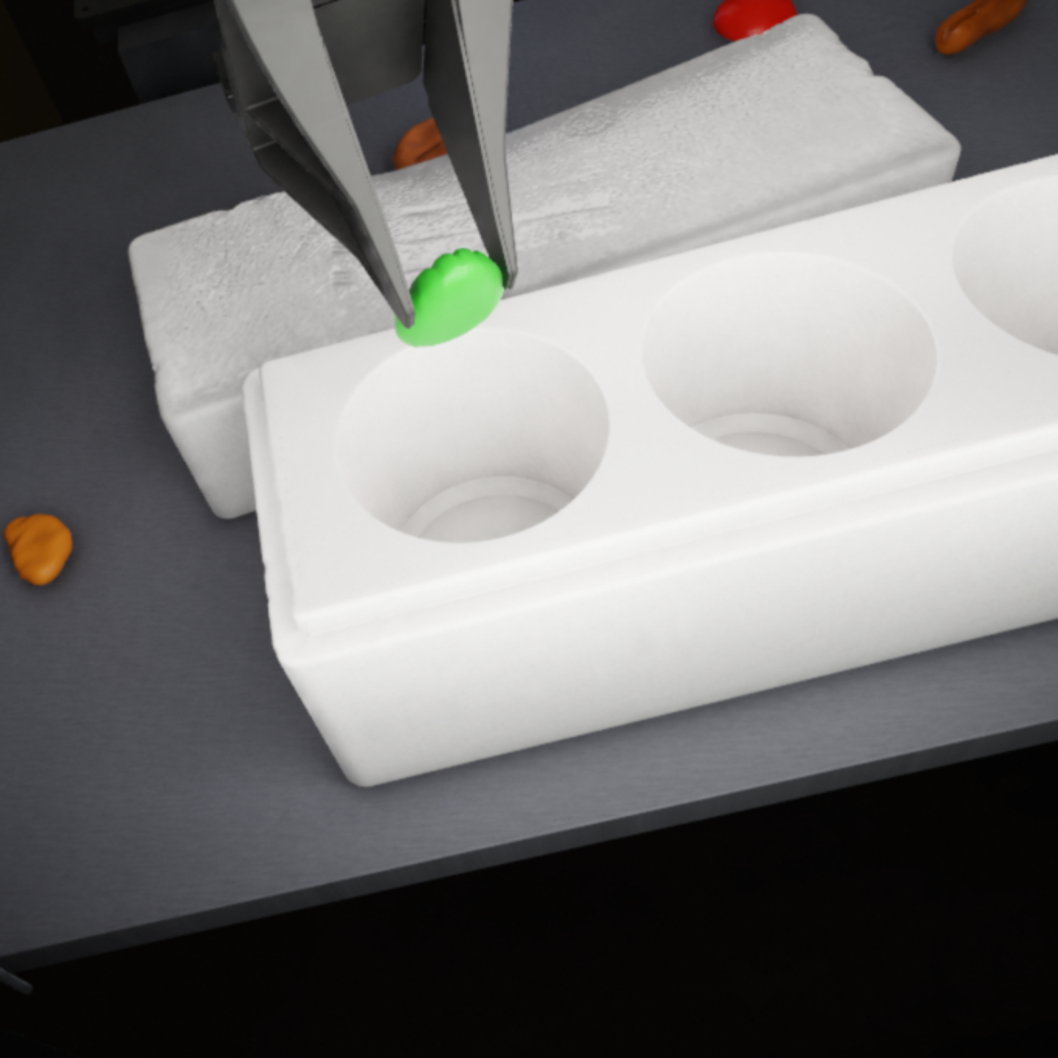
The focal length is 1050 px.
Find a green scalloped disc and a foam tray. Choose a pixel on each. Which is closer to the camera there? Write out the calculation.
Green scalloped disc: at (472, 287), depth ≈ 30.7 cm
Foam tray: at (748, 449), depth ≈ 47.3 cm
Depths: 30.7 < 47.3
Closer: green scalloped disc
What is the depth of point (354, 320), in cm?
49.2
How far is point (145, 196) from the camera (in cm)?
72.2
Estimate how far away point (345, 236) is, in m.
0.32
